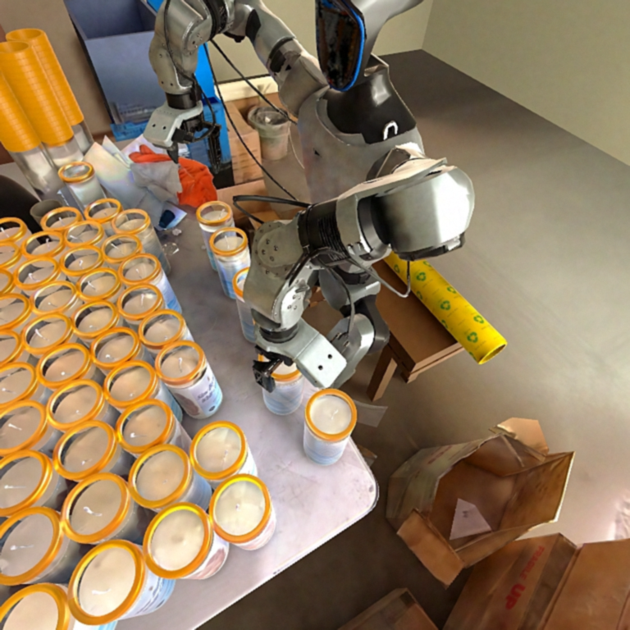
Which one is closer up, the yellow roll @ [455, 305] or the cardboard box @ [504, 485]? The yellow roll
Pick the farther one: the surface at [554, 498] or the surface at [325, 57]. The surface at [554, 498]
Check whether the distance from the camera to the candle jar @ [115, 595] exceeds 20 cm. Yes
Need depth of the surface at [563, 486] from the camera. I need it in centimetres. About 96.4 cm
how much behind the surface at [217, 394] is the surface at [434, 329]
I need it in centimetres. About 48.4 cm
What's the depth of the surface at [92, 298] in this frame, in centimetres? About 56.8 cm
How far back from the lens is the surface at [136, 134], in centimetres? About 152.0 cm
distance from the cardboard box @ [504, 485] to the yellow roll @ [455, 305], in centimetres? About 70.7 cm
